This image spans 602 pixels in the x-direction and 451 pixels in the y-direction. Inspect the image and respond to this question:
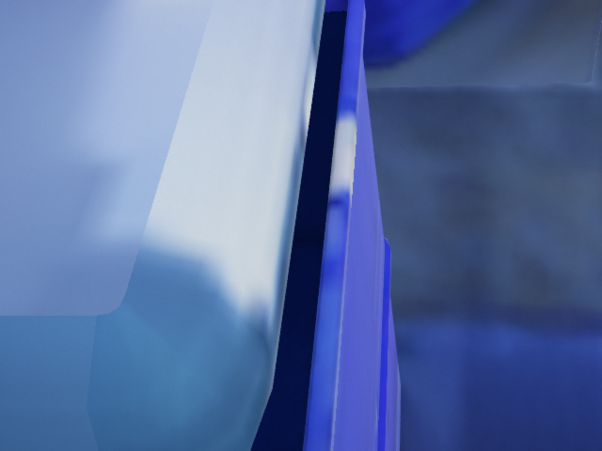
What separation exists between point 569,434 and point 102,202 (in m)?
0.95

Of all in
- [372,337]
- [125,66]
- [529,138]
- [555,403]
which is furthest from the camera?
[529,138]

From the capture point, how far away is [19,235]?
360 millimetres

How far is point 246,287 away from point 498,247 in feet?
3.50

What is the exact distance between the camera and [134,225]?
0.35 metres

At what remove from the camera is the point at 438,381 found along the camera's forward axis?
1.21 meters

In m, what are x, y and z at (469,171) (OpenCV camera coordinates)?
(0.331, -0.106, 1.489)

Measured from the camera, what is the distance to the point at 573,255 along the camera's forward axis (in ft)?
4.34

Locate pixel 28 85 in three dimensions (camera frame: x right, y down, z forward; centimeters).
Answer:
(-15.8, -8.1, 44.0)

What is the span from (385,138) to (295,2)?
1092 mm

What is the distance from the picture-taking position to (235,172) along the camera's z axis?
1.264 feet

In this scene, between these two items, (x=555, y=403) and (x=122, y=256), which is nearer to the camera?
(x=122, y=256)

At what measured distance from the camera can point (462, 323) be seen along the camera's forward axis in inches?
49.98

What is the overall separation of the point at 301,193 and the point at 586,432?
0.59 m

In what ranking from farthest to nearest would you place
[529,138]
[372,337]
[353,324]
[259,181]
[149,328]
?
[529,138] → [372,337] → [353,324] → [259,181] → [149,328]

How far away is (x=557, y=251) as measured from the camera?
1.33 metres

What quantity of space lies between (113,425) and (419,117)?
1373 mm

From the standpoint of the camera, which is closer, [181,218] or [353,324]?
[181,218]

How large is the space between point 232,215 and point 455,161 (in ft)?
3.94

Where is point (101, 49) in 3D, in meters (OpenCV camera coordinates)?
(-0.119, -0.105, 0.452)

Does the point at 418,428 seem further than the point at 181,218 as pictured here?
Yes

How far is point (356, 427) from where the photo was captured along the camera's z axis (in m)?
0.59

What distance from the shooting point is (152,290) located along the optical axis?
1.085ft
